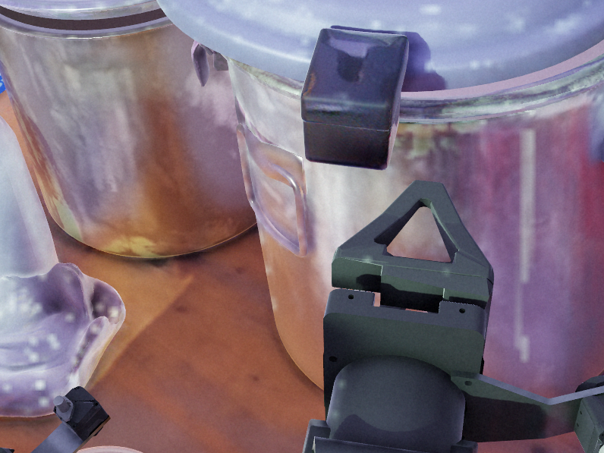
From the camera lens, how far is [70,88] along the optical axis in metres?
0.97

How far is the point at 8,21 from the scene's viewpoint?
0.95 metres

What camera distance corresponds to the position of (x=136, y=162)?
3.353 ft

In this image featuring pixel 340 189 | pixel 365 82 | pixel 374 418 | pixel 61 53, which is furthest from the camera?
pixel 61 53

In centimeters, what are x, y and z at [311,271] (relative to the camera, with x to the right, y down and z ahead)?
(0.7, 3.4, 86.4)

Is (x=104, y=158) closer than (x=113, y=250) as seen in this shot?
Yes

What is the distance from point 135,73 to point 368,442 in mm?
577

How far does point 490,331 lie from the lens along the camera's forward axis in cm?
84.5

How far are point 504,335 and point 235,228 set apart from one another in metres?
0.35

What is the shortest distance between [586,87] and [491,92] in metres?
0.06

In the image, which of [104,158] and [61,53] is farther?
[104,158]

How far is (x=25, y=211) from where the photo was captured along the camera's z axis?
101.9 centimetres

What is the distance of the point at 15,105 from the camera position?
1.05m

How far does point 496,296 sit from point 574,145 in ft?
0.43

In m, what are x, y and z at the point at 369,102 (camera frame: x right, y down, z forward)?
(0.037, -0.068, 0.627)

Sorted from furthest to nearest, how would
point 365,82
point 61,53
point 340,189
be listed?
point 61,53 > point 340,189 > point 365,82

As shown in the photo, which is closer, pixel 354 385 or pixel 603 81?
pixel 354 385

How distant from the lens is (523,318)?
0.84 m

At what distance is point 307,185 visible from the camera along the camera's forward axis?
799 mm

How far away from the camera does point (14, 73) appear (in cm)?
100.2

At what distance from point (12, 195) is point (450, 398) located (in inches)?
24.59

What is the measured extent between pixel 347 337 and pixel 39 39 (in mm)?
565

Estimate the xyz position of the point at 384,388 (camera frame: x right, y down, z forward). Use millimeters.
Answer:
(33, 65, 461)
